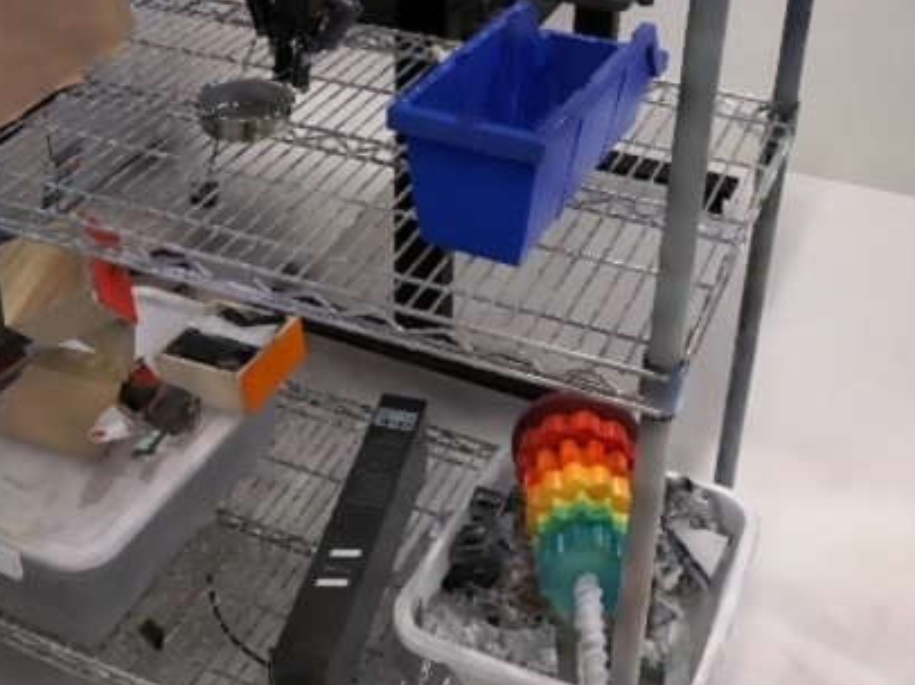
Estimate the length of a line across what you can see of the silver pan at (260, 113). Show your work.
Actual size ≈ 9.0 cm
Opposite edges: (198, 112), (292, 107)
Apparent size = √((292 − 198)² + (112 − 107)²) = 94 px
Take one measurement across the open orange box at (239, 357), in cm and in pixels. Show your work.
Actual size ≈ 14.0 cm
Opposite edges: (197, 315), (272, 390)
Apparent size = √((272 − 197)² + (390 − 315)²) = 106 px
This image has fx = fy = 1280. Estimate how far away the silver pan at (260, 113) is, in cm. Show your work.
Depth = focal length × actual size ÷ apparent size = 1280 × 9.0 ÷ 94 = 122.6 cm
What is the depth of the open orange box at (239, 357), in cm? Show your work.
Depth = focal length × actual size ÷ apparent size = 1280 × 14.0 ÷ 106 = 169.1 cm
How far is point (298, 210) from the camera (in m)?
2.582
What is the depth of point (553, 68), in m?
1.342
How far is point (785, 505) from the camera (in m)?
1.836
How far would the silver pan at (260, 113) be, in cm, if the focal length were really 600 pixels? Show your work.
Depth = focal length × actual size ÷ apparent size = 600 × 9.0 ÷ 94 = 57.4 cm
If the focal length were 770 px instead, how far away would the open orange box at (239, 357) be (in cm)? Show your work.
Depth = focal length × actual size ÷ apparent size = 770 × 14.0 ÷ 106 = 101.7 cm
